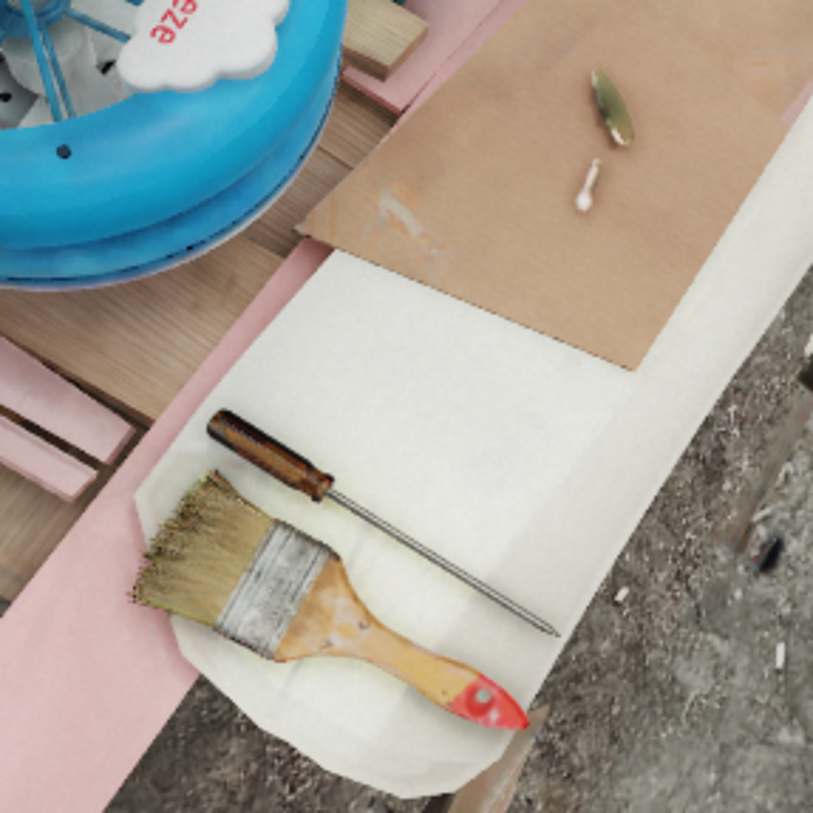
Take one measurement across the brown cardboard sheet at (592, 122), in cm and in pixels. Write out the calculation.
Actual span ≈ 20.0 cm
Opposite edges: (485, 40), (727, 225)
Span in pixels = sqrt((727 - 485)^2 + (225 - 40)^2) = 305 px
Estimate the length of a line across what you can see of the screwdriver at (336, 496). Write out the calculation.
Actual span ≈ 22.6 cm
Opposite edges: (210, 417), (560, 637)
Span in pixels = sqrt((560 - 210)^2 + (637 - 417)^2) = 413 px
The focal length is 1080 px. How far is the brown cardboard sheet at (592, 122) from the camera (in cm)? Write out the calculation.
Depth = focal length * actual span / span in pixels = 1080 * 20.0 / 305 = 70.8 cm
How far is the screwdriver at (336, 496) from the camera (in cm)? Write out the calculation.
Depth = focal length * actual span / span in pixels = 1080 * 22.6 / 413 = 59.1 cm
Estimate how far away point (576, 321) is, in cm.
66.1
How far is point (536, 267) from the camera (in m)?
0.667
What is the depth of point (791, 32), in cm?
77.2
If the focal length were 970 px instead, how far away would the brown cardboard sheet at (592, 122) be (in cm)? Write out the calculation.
Depth = focal length * actual span / span in pixels = 970 * 20.0 / 305 = 63.6 cm
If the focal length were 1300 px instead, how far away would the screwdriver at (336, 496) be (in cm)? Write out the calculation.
Depth = focal length * actual span / span in pixels = 1300 * 22.6 / 413 = 71.1 cm
